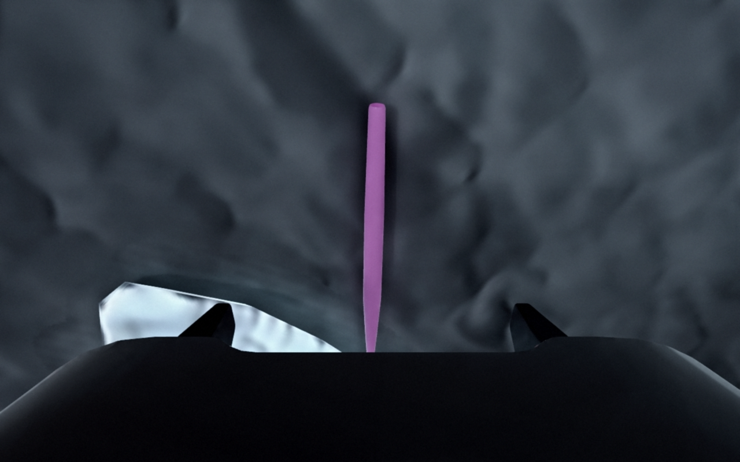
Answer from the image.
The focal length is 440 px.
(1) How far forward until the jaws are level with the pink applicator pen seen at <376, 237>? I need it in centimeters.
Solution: 3cm.
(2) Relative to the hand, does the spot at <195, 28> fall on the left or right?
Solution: Left.
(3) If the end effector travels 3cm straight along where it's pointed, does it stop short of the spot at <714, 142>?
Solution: Yes.
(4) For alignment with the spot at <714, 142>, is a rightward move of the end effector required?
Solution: Yes.
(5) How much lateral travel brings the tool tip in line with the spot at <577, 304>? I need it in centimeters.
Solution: 9cm right.
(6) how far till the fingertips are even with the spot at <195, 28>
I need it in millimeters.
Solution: 44mm.
